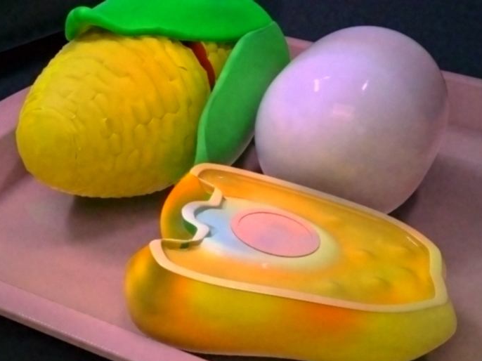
Tell me the width of the yellow toy bell pepper in the real world. Tell me briefly. About 5.6cm across.
From where the camera stands, is the white toy egg or the yellow toy bell pepper closer? Tell me briefly. The yellow toy bell pepper, by the look of it.
How far is the yellow toy bell pepper near (279,296) from the white toy egg near (365,81)? Tell me briefly. Estimated: 6.2cm.
